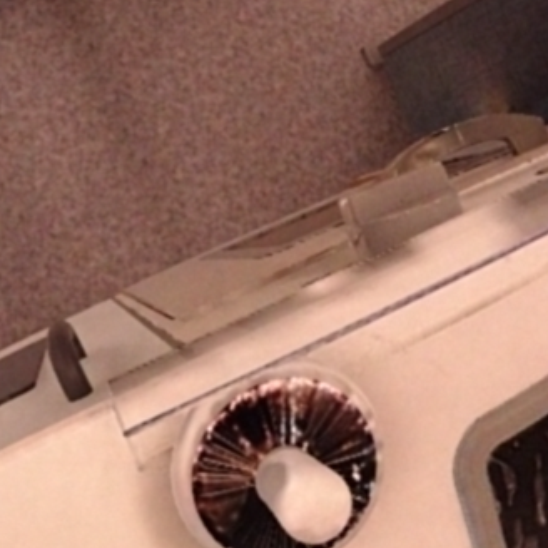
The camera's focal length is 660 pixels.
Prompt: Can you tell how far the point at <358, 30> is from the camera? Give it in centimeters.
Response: That's 85.2 centimeters.

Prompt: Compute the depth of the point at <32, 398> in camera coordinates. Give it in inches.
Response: About 9.2 inches from the camera.

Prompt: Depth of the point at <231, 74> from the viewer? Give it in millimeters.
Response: Its depth is about 800 millimeters.

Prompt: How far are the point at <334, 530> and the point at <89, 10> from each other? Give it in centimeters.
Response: approx 77.2 centimeters

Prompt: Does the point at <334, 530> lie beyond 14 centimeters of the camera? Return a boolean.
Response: false

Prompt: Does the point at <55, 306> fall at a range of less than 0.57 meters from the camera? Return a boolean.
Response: false

